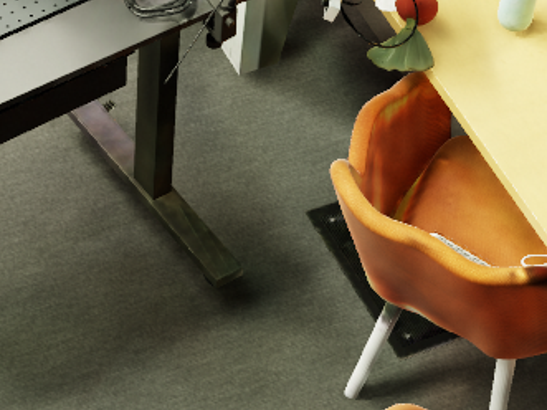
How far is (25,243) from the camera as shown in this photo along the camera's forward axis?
5019 millimetres

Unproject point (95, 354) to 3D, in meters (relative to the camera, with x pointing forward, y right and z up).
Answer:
(4.837, -0.375, -0.314)

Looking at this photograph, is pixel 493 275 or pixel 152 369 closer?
pixel 493 275

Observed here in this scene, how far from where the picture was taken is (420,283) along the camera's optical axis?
13.928ft

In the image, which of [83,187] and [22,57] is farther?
[83,187]

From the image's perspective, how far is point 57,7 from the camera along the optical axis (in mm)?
4194

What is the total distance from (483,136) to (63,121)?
129.5cm

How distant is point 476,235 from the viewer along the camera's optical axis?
4.54 meters

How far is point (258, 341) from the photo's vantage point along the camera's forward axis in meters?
4.89

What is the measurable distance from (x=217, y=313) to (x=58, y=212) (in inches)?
17.37

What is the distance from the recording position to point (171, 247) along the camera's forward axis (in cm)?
504.2

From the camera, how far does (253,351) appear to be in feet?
15.99

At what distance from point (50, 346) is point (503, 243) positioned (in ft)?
3.27

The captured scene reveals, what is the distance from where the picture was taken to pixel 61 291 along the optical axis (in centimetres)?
494.0

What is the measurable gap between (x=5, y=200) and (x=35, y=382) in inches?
19.80

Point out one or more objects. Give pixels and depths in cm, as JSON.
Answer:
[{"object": "toy", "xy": [387, 60], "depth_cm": 440.8}, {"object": "pale teal bottle", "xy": [516, 14], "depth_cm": 444.1}]

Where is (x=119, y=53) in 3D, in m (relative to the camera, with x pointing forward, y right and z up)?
(4.155, -0.276, 0.272)
